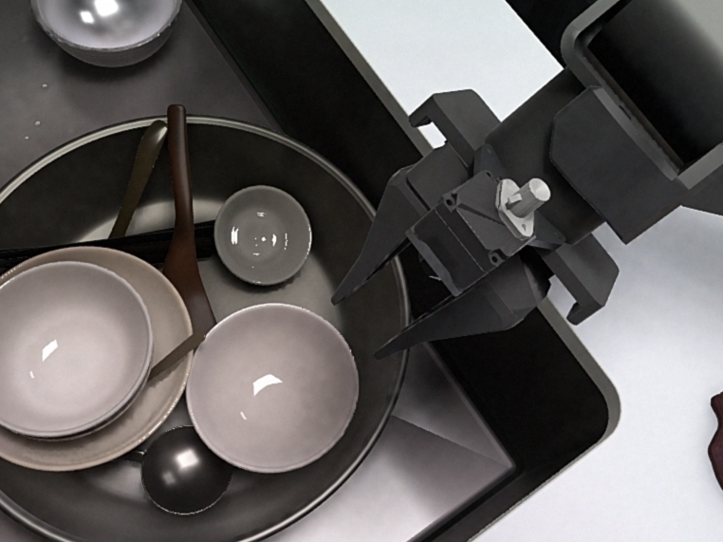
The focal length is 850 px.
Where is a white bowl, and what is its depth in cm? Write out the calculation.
Position in the image: (30, 364)
Endpoints: (20, 273), (95, 425)
Apparent span = sqrt((95 - 20)^2 + (425 - 273)^2) = 169 px
Real span: about 11.3 cm
Distance = focal length * real span / apparent span = 850 * 11.3 / 169 = 56.8 cm
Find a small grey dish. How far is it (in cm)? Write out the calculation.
Position in the image: (273, 236)
Endpoints: (214, 234), (312, 234)
Apparent span = 312 - 214 = 98 px
Real span: about 7.5 cm
Distance = focal length * real span / apparent span = 850 * 7.5 / 98 = 65.1 cm
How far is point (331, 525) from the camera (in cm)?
58.1
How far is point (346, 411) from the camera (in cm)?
56.6
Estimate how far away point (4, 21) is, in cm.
72.4
